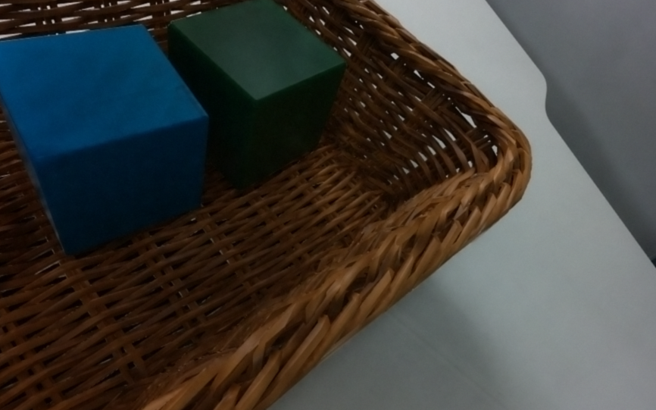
The camera is separated from the blue cube at pixel (123, 131) by 12.5 cm.
The basket at pixel (333, 282) appears at a camera distance of 11.5 cm.
Between the spot at (535, 10) and the spot at (382, 345), the greater distance from the camera belongs to the spot at (535, 10).
Out of the spot at (16, 62) and the spot at (385, 408), closest to the camera is the spot at (16, 62).
Straight-line distance, the basket at pixel (333, 282) to the green cube at pixel (289, 104): 7.6 cm.
The depth of the spot at (188, 333) is 15.0 cm.
distance from the spot at (535, 10) to the blue cube at pixel (123, 131) is roughly 39.5 cm
